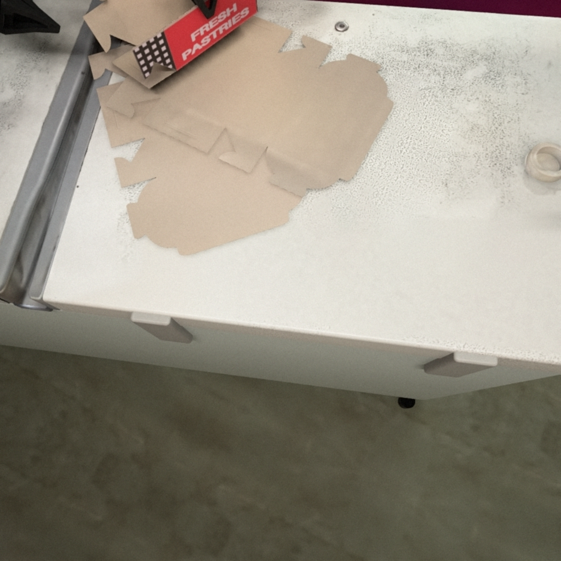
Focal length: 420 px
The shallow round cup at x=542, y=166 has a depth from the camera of six hundred sixty-six millimetres.
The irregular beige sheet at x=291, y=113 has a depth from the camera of seven hundred ten millimetres.
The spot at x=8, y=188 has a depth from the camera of six hundred eighty-four millimetres.
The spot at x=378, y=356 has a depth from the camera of seven hundred one millimetres.
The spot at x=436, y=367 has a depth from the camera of six hundred fifty-six millimetres.
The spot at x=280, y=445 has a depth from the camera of one thousand three hundred forty-one millimetres.
